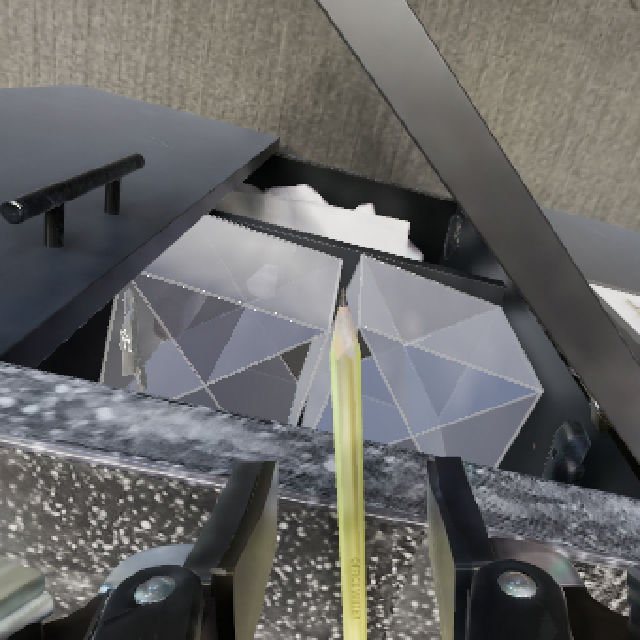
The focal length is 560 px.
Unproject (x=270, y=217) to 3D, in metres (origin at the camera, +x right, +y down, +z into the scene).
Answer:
(-0.070, -0.152, 0.832)

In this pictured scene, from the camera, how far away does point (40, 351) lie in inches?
10.03

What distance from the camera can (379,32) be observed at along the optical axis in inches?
5.87

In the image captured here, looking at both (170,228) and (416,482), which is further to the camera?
(170,228)

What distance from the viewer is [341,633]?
0.192 metres

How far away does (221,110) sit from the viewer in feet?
3.119

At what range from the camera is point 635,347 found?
0.385 metres

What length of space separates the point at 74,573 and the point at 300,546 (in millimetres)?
74

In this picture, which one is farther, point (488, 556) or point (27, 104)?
point (27, 104)

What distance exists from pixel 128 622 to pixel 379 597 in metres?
0.136

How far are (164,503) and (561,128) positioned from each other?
3.101 ft

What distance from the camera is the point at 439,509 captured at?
9.3 centimetres

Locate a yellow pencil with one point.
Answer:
(349, 509)

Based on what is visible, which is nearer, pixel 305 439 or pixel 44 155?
pixel 305 439

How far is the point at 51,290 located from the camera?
0.278 m

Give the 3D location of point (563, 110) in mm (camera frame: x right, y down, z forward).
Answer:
(411, -352, 895)

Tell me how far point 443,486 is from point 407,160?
91.8 centimetres

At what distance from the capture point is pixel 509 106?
901mm
